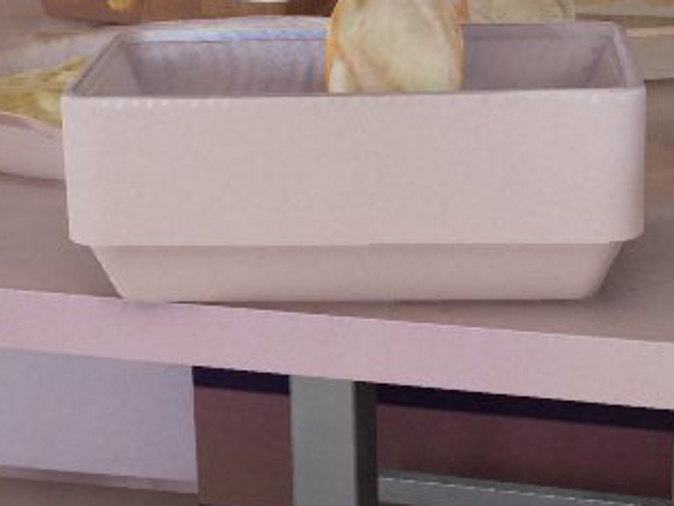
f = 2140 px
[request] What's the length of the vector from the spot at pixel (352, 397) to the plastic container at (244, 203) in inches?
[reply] 11 inches.
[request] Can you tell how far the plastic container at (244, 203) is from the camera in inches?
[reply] 30 inches.
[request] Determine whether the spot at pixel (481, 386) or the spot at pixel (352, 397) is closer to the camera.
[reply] The spot at pixel (481, 386).
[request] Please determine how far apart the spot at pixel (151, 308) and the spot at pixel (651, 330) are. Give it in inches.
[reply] 7 inches.
